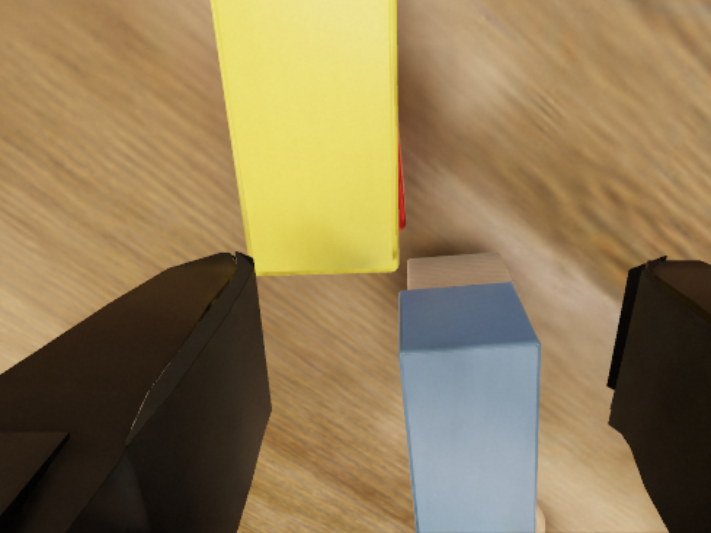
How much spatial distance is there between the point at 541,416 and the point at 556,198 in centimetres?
8.2

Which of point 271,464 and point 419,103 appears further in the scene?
point 271,464

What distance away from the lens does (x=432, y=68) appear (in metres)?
0.142

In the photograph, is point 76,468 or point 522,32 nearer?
point 76,468

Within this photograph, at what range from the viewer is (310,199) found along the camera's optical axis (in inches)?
3.80

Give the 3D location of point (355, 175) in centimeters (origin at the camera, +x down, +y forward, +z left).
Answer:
(-1.6, 9.4, 0.0)

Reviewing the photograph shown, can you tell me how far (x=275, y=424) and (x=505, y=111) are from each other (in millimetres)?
134

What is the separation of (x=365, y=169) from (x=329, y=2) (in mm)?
27

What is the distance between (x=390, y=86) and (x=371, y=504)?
0.175m

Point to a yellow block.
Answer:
[326, 13]

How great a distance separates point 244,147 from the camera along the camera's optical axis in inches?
3.68

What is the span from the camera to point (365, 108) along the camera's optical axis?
0.089 meters

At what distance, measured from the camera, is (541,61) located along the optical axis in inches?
5.46

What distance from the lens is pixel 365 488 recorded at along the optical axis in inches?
8.11

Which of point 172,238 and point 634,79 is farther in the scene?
point 172,238

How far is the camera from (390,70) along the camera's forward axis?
86 mm

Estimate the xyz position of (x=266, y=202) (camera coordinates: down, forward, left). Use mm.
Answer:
(-12, 97, 16)

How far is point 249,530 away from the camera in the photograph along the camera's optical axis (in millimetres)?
219

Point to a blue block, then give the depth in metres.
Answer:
[457,417], 0.116 metres
